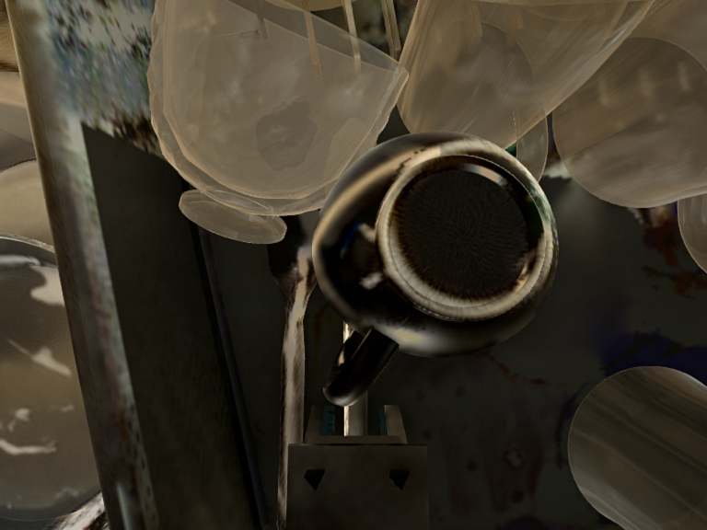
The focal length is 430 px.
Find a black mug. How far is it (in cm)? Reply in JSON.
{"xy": [465, 253], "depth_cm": 12.3}
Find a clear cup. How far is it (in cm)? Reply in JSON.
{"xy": [267, 93], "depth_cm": 11.3}
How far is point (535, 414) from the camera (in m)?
0.19
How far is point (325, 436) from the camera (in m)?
0.10
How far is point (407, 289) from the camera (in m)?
0.12
